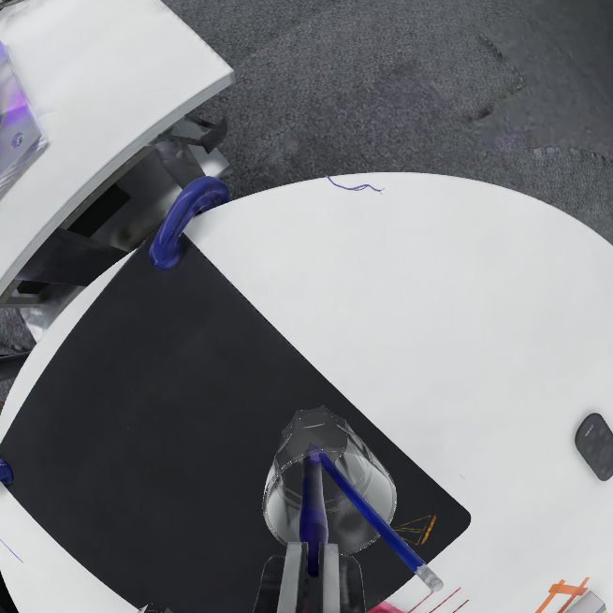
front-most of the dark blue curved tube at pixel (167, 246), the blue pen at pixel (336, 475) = the blue pen
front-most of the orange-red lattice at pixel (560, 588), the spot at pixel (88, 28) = the spot at pixel (88, 28)
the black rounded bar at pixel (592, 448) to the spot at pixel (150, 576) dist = 53.3 centimetres
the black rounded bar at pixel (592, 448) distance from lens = 30.9 centimetres
